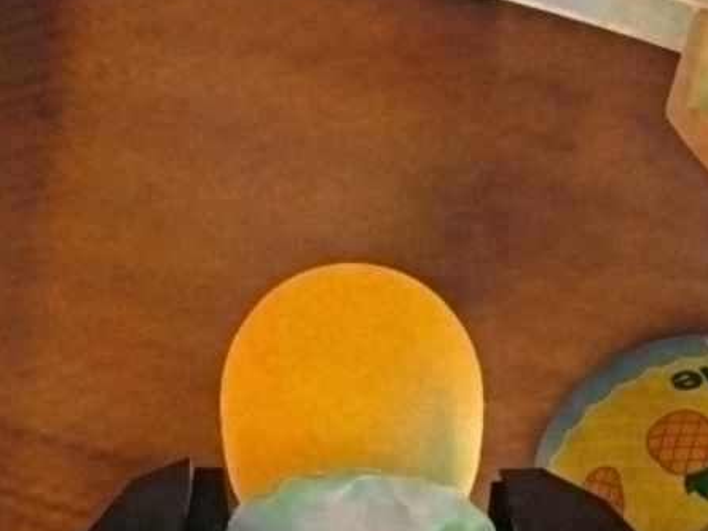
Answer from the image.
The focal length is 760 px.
<question>Is it more than 19 cm from the camera to the spot at pixel <389, 192>? Answer in JSON.</question>
<answer>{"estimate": false}</answer>
<question>Need depth of the spot at pixel <651, 198> from the camera. Use cm. Answer in JSON.</question>
<answer>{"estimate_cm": 14.2}</answer>
<question>How far back from the lens is the spot at pixel <192, 243>? Use cm. Answer in JSON.</question>
<answer>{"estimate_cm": 14.5}</answer>
<question>Figure out the depth difference between the spot at pixel <283, 173> and the closer spot at pixel <141, 496>
Use cm. Answer in JSON.</question>
<answer>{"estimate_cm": 6.4}</answer>
<question>Guess how far the spot at pixel <590, 367> is from the lens. Use cm. Answer in JSON.</question>
<answer>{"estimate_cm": 15.7}</answer>
<question>Need depth of the spot at pixel <241, 260> from the camera. Use cm. Answer in JSON.</question>
<answer>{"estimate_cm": 14.7}</answer>
<question>Tell me how far it is between the spot at pixel <241, 260> and the spot at pixel <141, 496>. Use cm. Answer in JSON.</question>
<answer>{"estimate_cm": 7.5}</answer>
